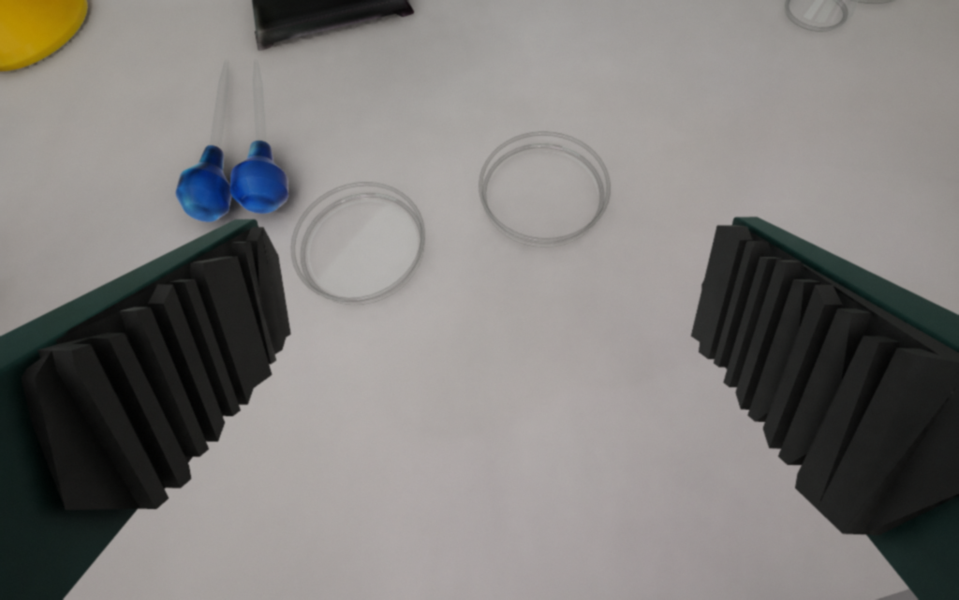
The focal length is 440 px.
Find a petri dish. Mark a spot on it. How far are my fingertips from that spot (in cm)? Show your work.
Where the fingertips would meet: at (490, 281), depth ≈ 8.3 cm
Petri dish: at (551, 182), depth ≈ 30.2 cm
Ahead = object depth − fingertip depth = 30.2 − 8.3 = 21.9 cm
Right of the fingertips ≈ 4.8 cm
Down from the fingertips ≈ -7.8 cm
Total distance = √(ahead² + right² + down²) = √(21.9² + 4.8² + (-7.8)²) = 23.7 cm
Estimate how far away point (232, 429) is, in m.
0.252
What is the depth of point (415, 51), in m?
0.355
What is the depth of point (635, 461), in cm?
23.6
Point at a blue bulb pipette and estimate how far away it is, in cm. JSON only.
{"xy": [258, 187], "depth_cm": 27.8}
